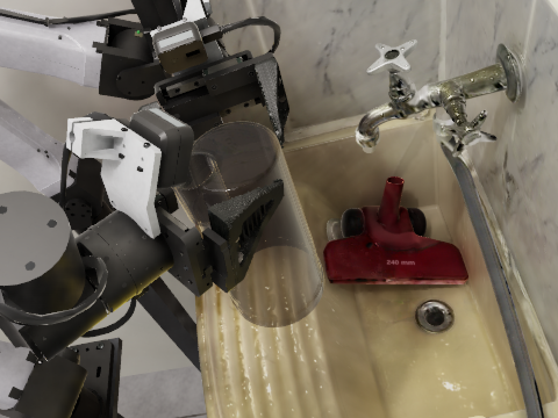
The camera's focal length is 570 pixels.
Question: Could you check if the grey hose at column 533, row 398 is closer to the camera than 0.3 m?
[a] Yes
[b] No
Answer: b

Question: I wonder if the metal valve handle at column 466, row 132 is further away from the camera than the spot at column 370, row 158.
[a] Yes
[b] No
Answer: b

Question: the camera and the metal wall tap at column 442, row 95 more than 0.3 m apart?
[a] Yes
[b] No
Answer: a

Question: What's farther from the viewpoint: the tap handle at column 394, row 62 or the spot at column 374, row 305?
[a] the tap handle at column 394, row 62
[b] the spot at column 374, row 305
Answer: b

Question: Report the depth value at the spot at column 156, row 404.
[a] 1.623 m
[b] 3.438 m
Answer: a

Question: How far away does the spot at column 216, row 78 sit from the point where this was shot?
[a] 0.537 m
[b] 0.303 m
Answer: a

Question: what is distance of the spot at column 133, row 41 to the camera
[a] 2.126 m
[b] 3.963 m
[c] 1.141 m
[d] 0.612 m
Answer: d

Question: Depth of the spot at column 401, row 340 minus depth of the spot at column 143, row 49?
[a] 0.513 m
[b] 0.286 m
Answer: b

